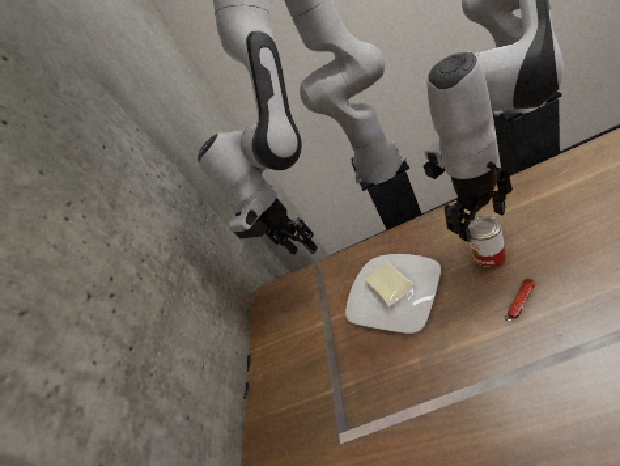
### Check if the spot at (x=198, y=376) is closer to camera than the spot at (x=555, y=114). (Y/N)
Y.

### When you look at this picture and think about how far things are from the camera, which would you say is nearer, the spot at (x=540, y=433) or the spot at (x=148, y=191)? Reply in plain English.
The spot at (x=540, y=433) is closer.

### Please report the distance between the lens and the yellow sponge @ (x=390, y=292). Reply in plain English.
Roughly 29.2 inches from the viewpoint.

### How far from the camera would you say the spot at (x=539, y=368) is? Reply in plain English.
Depth: 21.2 inches.

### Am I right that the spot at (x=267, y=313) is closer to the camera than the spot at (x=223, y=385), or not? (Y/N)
N.

